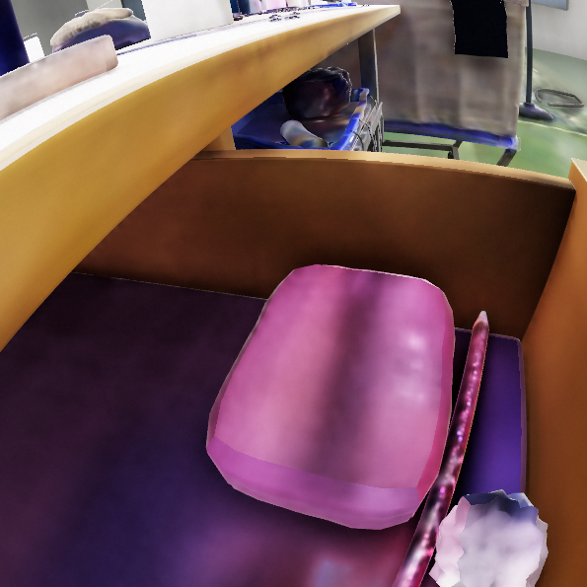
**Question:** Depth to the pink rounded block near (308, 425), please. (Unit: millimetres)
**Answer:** approx. 113 millimeters

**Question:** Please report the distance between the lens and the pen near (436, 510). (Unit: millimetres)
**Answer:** approx. 111 millimeters

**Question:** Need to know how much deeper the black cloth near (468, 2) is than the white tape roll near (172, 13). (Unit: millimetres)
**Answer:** approx. 465 millimeters

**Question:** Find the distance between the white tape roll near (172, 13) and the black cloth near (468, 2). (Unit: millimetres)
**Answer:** approx. 840 millimeters

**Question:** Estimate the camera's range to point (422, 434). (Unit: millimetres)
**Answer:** approx. 107 millimeters

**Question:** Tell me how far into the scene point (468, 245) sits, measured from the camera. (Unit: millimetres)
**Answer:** approx. 159 millimeters

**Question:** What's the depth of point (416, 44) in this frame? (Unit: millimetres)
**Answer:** approx. 828 millimeters

